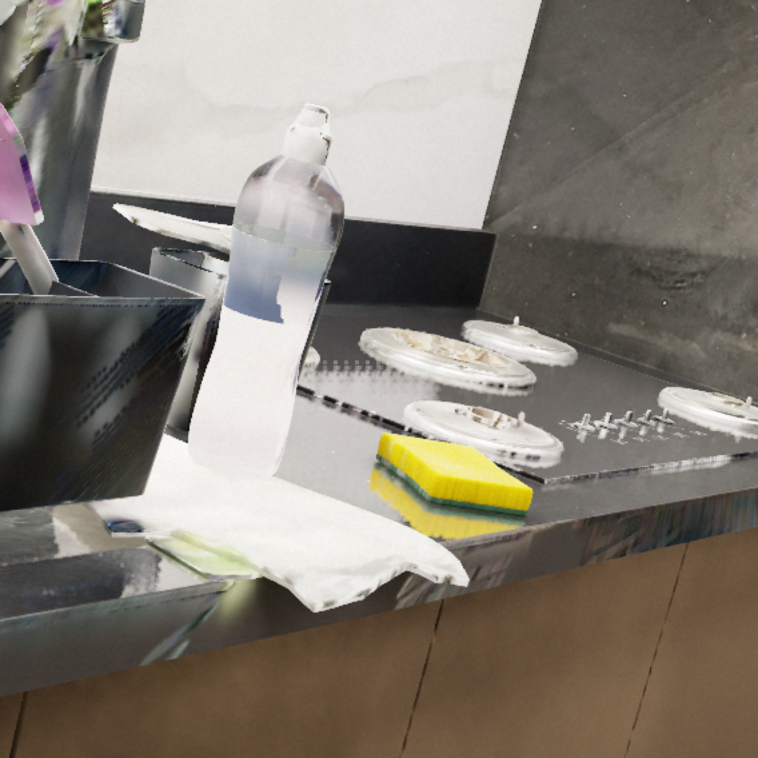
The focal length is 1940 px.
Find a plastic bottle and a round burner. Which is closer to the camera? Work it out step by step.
Plastic bottle: at (256, 342), depth ≈ 121.7 cm
Round burner: at (678, 398), depth ≈ 200.8 cm
Comparison: 121.7 < 200.8
Answer: plastic bottle
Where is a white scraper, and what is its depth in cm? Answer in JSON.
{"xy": [203, 234], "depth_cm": 141.1}
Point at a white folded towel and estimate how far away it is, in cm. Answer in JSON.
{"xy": [359, 561], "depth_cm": 112.9}
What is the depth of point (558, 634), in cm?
160.9
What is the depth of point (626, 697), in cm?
178.2
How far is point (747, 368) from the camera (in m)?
2.219
